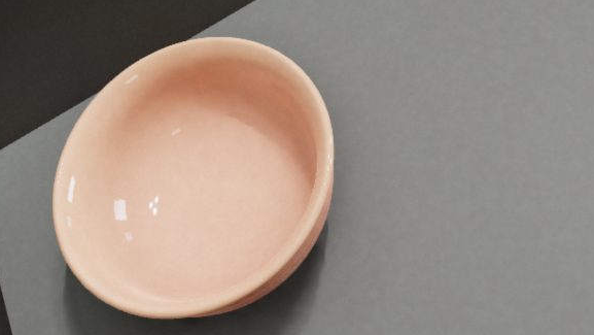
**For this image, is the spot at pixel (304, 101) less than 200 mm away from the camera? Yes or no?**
No.

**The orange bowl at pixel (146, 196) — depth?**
351 mm.

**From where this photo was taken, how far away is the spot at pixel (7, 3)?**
442 mm.

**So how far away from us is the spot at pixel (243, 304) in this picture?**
303 mm.

